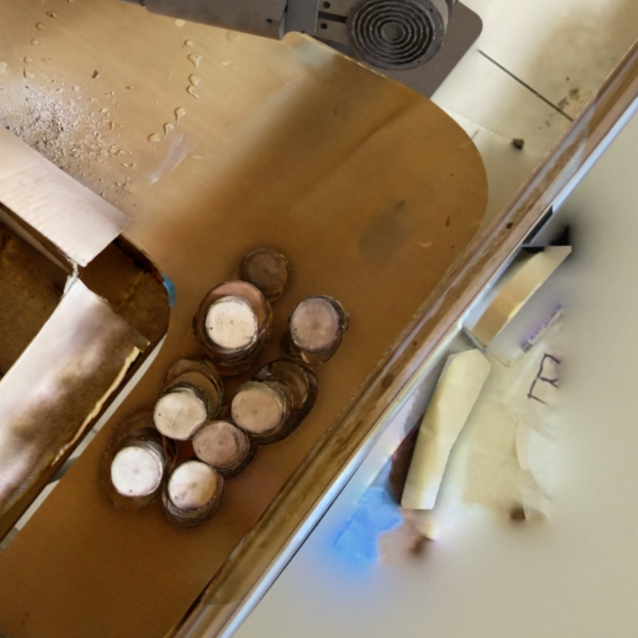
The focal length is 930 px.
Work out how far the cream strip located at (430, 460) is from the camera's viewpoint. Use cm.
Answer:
72.4
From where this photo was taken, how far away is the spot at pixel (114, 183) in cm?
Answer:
89.7
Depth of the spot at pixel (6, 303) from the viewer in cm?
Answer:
94.0
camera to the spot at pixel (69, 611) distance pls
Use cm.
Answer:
83.7
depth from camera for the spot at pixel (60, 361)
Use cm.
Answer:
82.6
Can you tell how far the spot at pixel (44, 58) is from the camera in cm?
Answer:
91.3
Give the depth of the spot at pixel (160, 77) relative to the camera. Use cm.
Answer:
91.4
